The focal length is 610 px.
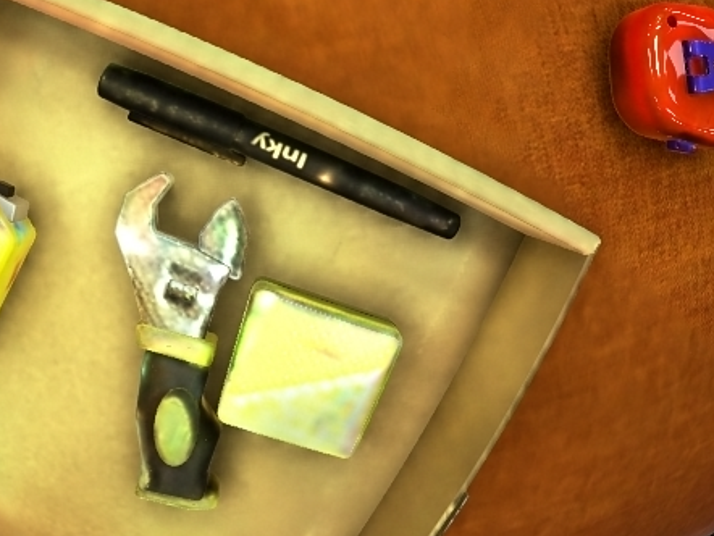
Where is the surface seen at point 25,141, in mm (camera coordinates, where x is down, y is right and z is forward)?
(-46, -122, 196)

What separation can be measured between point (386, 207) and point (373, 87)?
0.147 ft

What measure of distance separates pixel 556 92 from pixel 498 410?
12.2 cm

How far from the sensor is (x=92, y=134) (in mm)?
200

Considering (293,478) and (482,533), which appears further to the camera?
(482,533)

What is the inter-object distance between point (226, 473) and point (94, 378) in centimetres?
6.5

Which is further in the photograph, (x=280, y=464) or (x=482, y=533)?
(x=482, y=533)

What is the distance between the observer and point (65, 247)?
8.11 inches

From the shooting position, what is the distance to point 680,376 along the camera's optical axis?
0.849 feet

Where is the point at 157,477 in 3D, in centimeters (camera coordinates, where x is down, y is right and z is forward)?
(8.0, -7.2, 21.0)

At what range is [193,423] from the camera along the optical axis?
20.6 cm

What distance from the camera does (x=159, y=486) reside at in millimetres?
210

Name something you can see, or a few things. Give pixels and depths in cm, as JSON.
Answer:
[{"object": "pale yellow-green block", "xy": [319, 402], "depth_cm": 20.7}, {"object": "stubby wrench", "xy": [170, 272], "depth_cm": 19.9}, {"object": "black capped marker", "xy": [214, 131], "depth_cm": 19.3}]

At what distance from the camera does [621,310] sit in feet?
0.806

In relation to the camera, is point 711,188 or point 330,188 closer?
point 330,188

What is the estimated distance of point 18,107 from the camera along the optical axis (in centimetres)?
19.3

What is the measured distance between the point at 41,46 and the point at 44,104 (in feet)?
0.074

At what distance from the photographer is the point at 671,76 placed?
0.193 meters
